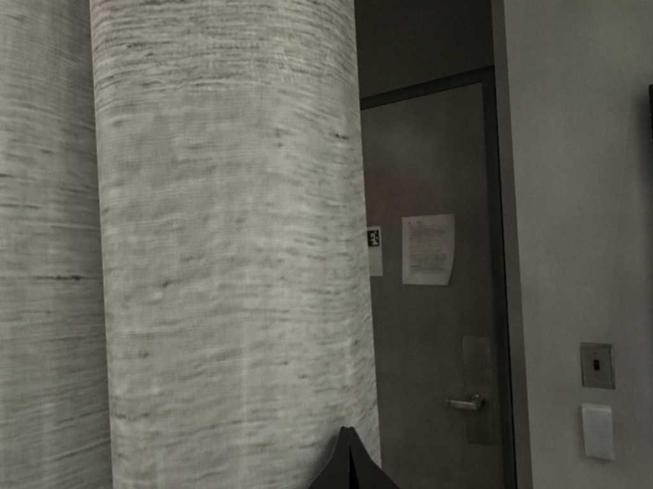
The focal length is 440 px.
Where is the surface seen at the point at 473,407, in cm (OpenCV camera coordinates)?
(52.9, 58.9, 157.4)

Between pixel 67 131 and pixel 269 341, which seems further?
pixel 67 131

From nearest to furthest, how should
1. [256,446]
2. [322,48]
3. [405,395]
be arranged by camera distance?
1. [256,446]
2. [322,48]
3. [405,395]

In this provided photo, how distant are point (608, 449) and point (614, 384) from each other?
0.514 feet

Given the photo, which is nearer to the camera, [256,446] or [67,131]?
[256,446]

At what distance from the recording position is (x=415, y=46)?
1755mm

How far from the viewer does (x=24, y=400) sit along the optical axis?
20.6 centimetres

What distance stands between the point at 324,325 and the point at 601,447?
1.201 metres

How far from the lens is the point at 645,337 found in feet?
3.442

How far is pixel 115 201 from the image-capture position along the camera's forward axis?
18.4 centimetres

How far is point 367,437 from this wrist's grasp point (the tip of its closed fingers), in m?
0.031

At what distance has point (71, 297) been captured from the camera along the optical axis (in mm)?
227

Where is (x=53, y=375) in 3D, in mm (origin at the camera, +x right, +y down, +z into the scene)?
(-135, 65, 217)

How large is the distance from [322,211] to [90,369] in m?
0.153

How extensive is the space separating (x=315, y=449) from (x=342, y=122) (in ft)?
0.492

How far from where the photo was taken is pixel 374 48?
1850 mm

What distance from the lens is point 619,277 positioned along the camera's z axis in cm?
107.5

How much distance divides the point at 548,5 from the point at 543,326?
2.833 ft

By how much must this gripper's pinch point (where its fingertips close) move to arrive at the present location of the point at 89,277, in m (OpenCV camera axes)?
(-0.138, -0.067, 0.047)

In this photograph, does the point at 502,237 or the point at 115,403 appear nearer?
the point at 115,403

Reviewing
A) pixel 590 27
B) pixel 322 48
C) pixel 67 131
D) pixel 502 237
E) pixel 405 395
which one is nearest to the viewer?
pixel 322 48

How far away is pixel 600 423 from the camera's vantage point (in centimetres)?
107.3

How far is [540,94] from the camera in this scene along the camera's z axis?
118.2 cm

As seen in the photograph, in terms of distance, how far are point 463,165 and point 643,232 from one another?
716mm

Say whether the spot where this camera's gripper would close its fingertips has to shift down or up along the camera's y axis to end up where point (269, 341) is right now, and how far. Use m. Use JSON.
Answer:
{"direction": "up", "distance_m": 0.045}

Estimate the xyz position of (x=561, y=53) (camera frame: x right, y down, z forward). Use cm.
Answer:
(62.0, -50.4, 115.3)

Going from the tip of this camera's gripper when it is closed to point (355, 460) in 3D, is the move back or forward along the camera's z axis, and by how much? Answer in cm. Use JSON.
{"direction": "back", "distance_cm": 2.9}
